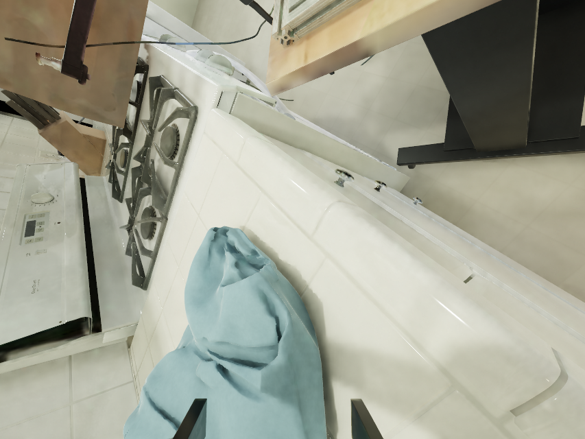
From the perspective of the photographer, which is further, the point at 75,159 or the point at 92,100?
the point at 75,159

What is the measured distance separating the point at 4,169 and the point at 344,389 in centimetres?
140.0

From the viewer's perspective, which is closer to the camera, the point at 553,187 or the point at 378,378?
the point at 378,378

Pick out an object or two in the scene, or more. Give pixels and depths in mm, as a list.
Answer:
- stove knob (218, 59): 478 mm
- burner grate (190, 109): 398 mm
- stove grate (142, 282): 559 mm

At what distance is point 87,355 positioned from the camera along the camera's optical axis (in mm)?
522

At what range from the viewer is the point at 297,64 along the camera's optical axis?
0.40 meters

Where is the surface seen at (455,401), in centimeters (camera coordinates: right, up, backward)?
(9.3, -10.6, -14.2)

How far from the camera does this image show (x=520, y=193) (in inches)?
32.04

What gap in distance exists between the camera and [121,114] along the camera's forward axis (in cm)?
63.8

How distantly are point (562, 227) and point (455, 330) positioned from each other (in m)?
0.93

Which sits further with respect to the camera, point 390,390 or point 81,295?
point 81,295

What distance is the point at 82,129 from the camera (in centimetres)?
96.4

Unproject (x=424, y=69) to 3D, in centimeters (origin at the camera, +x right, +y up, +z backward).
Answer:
(54.8, 63.3, -103.0)

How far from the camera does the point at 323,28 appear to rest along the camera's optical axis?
1.192 ft

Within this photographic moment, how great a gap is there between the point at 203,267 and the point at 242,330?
84mm

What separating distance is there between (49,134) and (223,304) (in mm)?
1212

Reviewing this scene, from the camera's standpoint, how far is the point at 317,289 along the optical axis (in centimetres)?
21.0

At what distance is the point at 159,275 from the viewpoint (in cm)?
46.9
